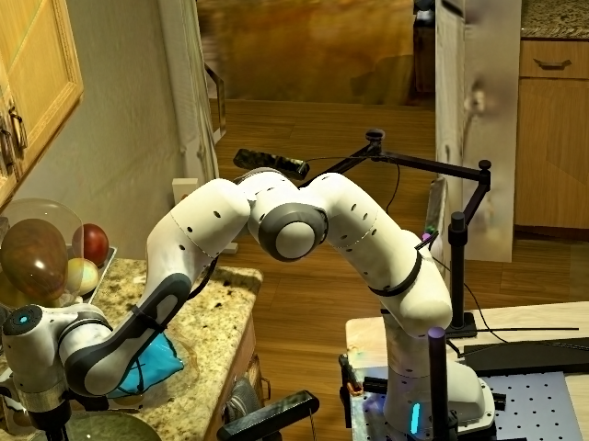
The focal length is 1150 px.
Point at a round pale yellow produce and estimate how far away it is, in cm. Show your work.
Position in the image: (88, 273)
Edges: (87, 292), (92, 262)
Span in the image = √((92 - 87)² + (292 - 262)²) = 30 px
Actual span ≈ 7.1 cm
Depth = focal length · actual span / span in the image = 1150 · 7.1 / 30 = 272.2 cm
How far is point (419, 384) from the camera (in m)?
2.233
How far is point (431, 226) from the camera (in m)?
3.384
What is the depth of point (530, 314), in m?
2.639
